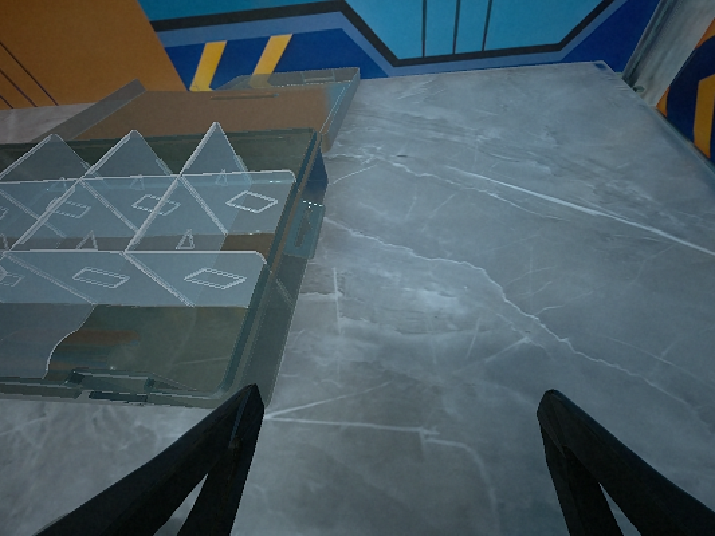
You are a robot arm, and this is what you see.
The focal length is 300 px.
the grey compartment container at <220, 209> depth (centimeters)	22.0
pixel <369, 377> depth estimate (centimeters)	16.2
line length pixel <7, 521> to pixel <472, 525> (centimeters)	21.4
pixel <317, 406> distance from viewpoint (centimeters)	15.8
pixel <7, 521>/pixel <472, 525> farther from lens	pixel <7, 521>
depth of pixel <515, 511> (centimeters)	11.9
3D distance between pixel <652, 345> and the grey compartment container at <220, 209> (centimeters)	27.8
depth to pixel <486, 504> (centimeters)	12.2
